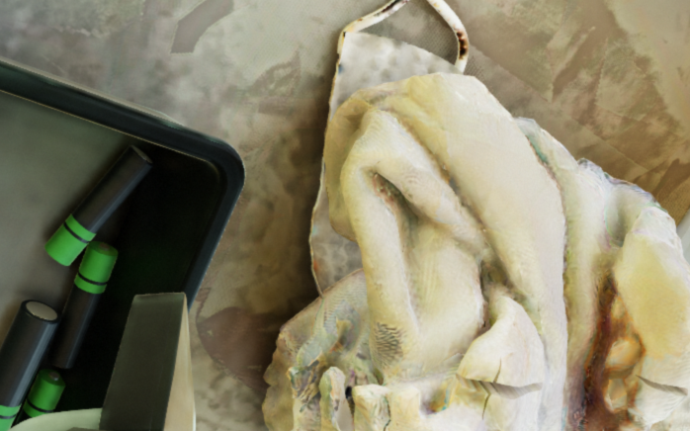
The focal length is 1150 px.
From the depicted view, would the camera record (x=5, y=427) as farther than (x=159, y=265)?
Yes

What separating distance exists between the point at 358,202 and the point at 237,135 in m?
0.060

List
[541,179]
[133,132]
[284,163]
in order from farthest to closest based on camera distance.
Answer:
[284,163] > [541,179] > [133,132]

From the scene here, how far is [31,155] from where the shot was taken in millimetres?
358

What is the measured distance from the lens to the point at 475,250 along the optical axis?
36.5 cm

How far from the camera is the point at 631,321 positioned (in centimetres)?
37.9

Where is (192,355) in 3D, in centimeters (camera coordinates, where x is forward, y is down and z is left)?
(41.8, 5.1, 5.5)

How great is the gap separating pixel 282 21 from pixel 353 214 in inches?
2.85

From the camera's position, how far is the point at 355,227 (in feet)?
1.151

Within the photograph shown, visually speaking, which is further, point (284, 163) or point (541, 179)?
point (284, 163)

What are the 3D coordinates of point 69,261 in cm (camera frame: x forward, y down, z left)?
(36.8, 1.5, 8.8)

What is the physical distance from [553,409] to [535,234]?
59 mm

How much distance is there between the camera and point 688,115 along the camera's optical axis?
0.453 metres

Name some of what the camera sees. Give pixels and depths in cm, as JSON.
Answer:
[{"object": "crumpled off-white cloth", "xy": [532, 257], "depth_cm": 36.2}, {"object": "battery", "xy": [65, 332], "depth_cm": 37.8}]

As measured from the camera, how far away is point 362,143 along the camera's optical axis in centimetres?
35.2

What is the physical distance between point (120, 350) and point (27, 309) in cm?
24.3

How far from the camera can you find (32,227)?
368 millimetres

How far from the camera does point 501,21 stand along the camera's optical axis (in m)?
0.406
